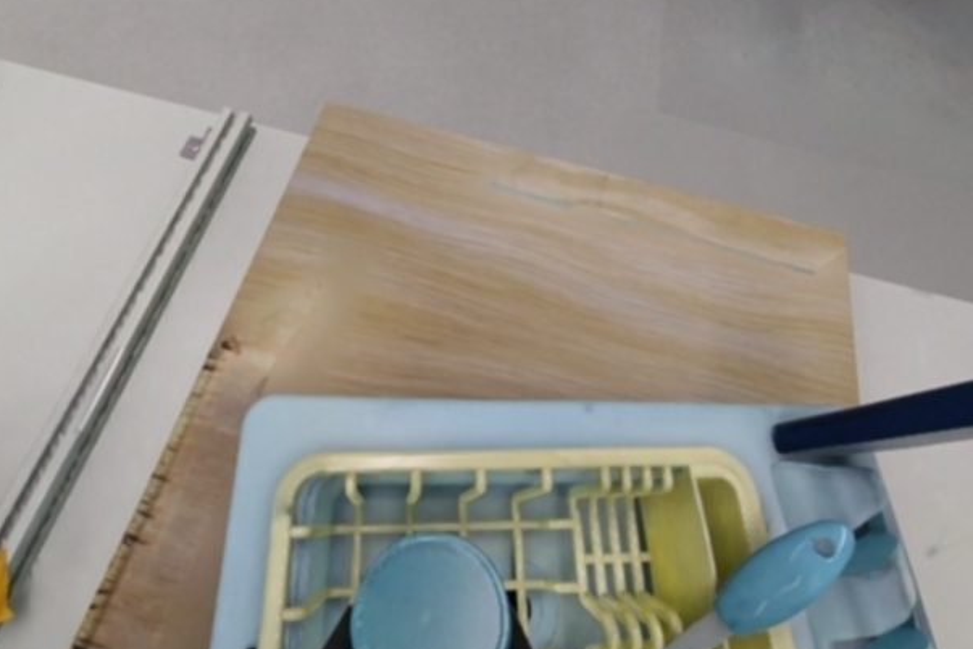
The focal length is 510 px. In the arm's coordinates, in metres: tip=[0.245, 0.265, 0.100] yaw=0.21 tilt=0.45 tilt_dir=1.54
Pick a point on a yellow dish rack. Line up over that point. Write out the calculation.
Yellow dish rack: at (710, 523)
Spot straight below the gripper: (415, 577)
Gap right in the picture ≈ 0.122 m
Gap up in the picture ≈ 0.024 m
Picture right, in the arm's axes = (cos(yaw), sin(yaw)) = (cos(0.21), sin(0.21)) = (0.978, 0.208)
Picture up, in the arm's axes = (-sin(yaw), cos(yaw)) = (-0.208, 0.978)
Move = gap right × picture right + gap up × picture up = 0.122 × (0.978, 0.208) + 0.024 × (-0.208, 0.978) = (0.114, 0.049) m
Goal = tip + move = (0.245, 0.265) + (0.114, 0.049) = (0.359, 0.314) m
Distance to move = √(0.114² + 0.049²) = 0.124 m
Lined up already (within 0.02 m)? 0.124 ≥ 0.02, so no
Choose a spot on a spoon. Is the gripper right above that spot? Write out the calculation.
Spoon: at (764, 606)
Spot straight below the gripper: (415, 577)
Gap right in the picture ≈ 0.113 m
Gap up in the picture ≈ -0.001 m
Picture right, in the arm's axes = (cos(yaw), sin(yaw)) = (cos(0.21), sin(0.21)) = (0.978, 0.208)
Picture up, in the arm's axes = (-sin(yaw), cos(yaw)) = (-0.208, 0.978)
Move = gap right × picture right + gap up × picture up = 0.113 × (0.978, 0.208) + (-0.001) × (-0.208, 0.978) = (0.111, 0.023) m
Goal = tip + move = (0.245, 0.265) + (0.111, 0.023) = (0.356, 0.288) m
Distance to move = √(0.111² + 0.023²) = 0.113 m
Lined up (within 0.02 m)? 0.113 ≥ 0.02, so no
